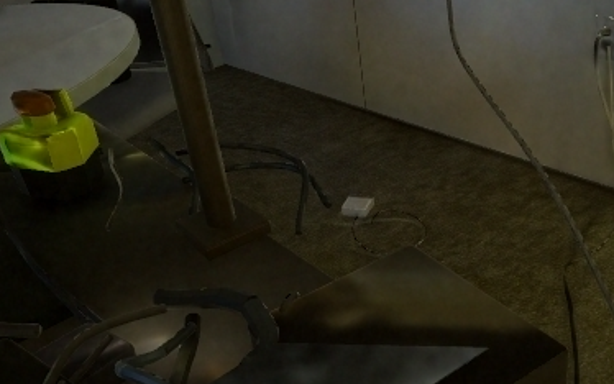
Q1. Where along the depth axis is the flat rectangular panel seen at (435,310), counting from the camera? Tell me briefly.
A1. Maybe 0.36 metres.

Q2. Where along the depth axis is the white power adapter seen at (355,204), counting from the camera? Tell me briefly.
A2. Maybe 2.02 metres.

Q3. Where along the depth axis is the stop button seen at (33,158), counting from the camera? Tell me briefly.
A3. Maybe 0.61 metres.

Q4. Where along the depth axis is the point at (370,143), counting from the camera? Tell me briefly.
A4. Maybe 2.48 metres.

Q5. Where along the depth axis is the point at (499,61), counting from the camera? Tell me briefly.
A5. Maybe 2.10 metres.

